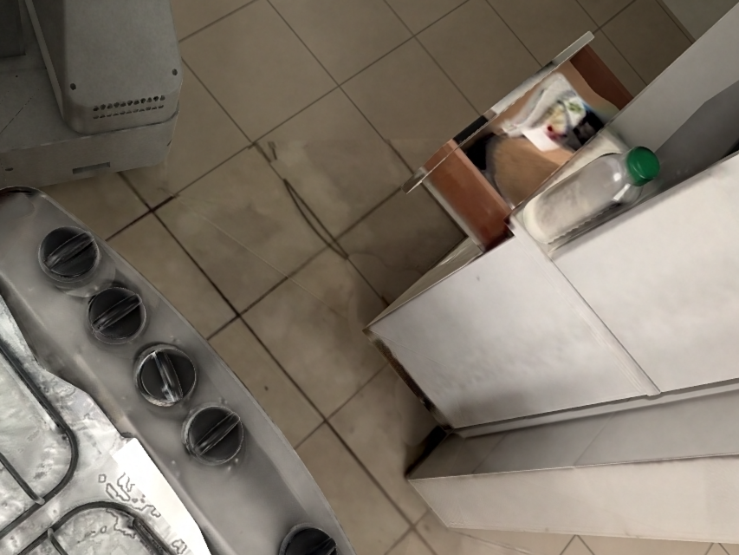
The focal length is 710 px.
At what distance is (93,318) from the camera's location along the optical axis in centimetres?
61.3

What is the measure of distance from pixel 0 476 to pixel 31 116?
0.928 meters

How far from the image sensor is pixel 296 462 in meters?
0.662

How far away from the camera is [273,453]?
2.152 ft

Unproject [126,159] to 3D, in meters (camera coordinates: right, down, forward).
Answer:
(-0.513, -0.247, 1.471)

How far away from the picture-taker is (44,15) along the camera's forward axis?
48.22 inches

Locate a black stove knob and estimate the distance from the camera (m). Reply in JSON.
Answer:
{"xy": [165, 378], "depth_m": 0.610}

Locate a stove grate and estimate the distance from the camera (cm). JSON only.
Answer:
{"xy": [35, 402], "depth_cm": 57.1}

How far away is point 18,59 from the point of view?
1316 mm

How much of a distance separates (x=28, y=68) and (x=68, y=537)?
1.050 m

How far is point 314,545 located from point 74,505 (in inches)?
8.14

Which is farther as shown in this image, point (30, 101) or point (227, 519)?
point (30, 101)

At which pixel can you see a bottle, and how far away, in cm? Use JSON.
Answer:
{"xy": [612, 171], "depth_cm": 89.8}

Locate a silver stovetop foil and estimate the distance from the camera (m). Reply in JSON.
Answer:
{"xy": [132, 463], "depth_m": 0.587}

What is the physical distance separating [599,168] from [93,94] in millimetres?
864

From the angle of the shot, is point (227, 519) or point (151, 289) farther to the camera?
point (151, 289)

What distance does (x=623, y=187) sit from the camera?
89.6 cm

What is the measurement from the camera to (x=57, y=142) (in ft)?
4.255

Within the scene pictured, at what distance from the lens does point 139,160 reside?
1500 millimetres

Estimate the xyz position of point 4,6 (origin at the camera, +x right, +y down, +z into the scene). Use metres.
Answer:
(-0.618, -0.459, 1.179)

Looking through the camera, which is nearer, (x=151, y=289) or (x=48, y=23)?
(x=151, y=289)
